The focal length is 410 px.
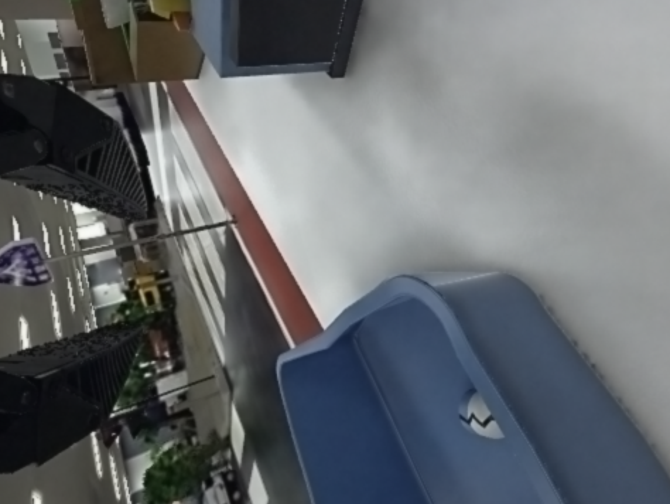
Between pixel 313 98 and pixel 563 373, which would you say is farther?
pixel 313 98

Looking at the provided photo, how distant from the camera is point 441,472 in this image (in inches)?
13.47

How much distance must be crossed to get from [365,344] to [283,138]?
24.6 cm

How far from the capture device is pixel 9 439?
0.318 ft

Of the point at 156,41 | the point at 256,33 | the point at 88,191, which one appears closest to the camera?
the point at 88,191

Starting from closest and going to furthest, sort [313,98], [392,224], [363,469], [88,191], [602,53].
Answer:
[88,191], [602,53], [392,224], [363,469], [313,98]

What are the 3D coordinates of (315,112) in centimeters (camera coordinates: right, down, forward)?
(-2.1, -13.2, 39.4)

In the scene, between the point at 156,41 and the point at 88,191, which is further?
the point at 156,41

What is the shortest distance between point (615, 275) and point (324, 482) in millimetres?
274

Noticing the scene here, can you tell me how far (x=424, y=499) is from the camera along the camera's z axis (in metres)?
0.37

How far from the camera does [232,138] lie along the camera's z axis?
0.63m

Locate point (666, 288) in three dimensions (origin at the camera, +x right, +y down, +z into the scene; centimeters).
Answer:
(13.5, 1.5, 18.1)

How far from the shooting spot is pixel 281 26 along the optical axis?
0.753ft

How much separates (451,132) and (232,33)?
0.459 feet

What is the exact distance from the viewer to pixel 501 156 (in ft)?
0.76

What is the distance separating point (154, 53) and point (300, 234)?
0.38 meters

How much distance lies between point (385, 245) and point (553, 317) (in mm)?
145

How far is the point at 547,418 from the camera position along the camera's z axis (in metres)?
0.17

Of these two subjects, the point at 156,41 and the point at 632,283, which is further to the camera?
the point at 156,41

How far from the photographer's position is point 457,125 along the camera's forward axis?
0.25 metres

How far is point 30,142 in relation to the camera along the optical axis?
0.10 meters

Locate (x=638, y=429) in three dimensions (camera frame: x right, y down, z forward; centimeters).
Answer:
(13.5, 8.0, 19.6)

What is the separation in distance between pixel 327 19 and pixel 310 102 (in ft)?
0.53
